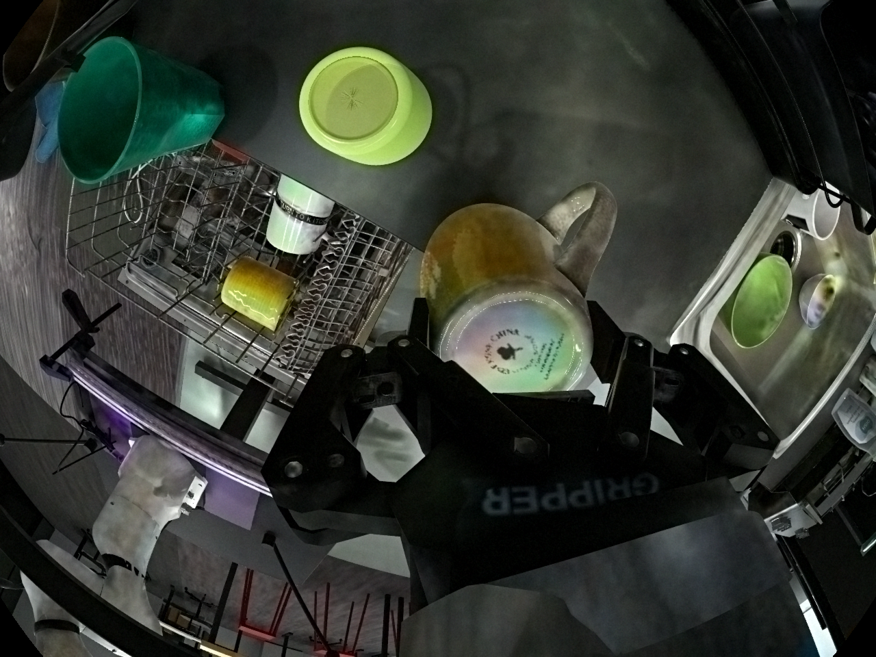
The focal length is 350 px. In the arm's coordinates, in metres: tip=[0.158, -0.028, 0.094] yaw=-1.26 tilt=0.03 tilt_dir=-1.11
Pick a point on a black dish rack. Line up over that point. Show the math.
Black dish rack: at (770, 123)
Going straight down, the gripper lands at: (477, 248)
Gap right in the image ≈ 0.243 m
Gap up in the image ≈ 0.142 m
Image right, in the arm's axes = (cos(yaw), sin(yaw)) = (cos(-1.26), sin(-1.26)) = (0.306, -0.952)
Image up, in the arm's axes = (-sin(yaw), cos(yaw)) = (0.952, 0.306)
Move = gap right * image right + gap up * image up = 0.243 * (0.306, -0.952) + 0.142 * (0.952, 0.306) = (0.210, -0.188) m
Goal = tip + move = (0.158, -0.028) + (0.210, -0.188) = (0.368, -0.216) m
Length of the move = sqrt(0.210^2 + (-0.188)^2) = 0.282 m
Lined up before the move (within 0.02 m)? 0.282 >= 0.02, so no
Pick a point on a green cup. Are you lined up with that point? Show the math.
Green cup: at (104, 118)
Going straight down, the gripper lands at: (477, 248)
Gap right in the image ≈ -0.262 m
Gap up in the image ≈ 0.137 m
Image right, in the arm's axes = (cos(yaw), sin(yaw)) = (cos(-1.26), sin(-1.26)) = (0.306, -0.952)
Image up, in the arm's axes = (-sin(yaw), cos(yaw)) = (0.952, 0.306)
Move = gap right * image right + gap up * image up = -0.262 * (0.306, -0.952) + 0.137 * (0.952, 0.306) = (0.050, 0.291) m
Goal = tip + move = (0.158, -0.028) + (0.050, 0.291) = (0.208, 0.263) m
Length of the move = sqrt(0.050^2 + 0.291^2) = 0.295 m
Lined up (within 0.02 m)? 0.295 >= 0.02, so no
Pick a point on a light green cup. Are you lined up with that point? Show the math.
Light green cup: at (335, 102)
Going straight down, the gripper lands at: (477, 248)
Gap right in the image ≈ -0.080 m
Gap up in the image ≈ 0.099 m
Image right, in the arm's axes = (cos(yaw), sin(yaw)) = (cos(-1.26), sin(-1.26)) = (0.306, -0.952)
Image up, in the arm's axes = (-sin(yaw), cos(yaw)) = (0.952, 0.306)
Move = gap right * image right + gap up * image up = -0.080 * (0.306, -0.952) + 0.099 * (0.952, 0.306) = (0.070, 0.106) m
Goal = tip + move = (0.158, -0.028) + (0.070, 0.106) = (0.228, 0.078) m
Length of the move = sqrt(0.070^2 + 0.106^2) = 0.127 m
Lined up (within 0.02 m)? 0.127 >= 0.02, so no
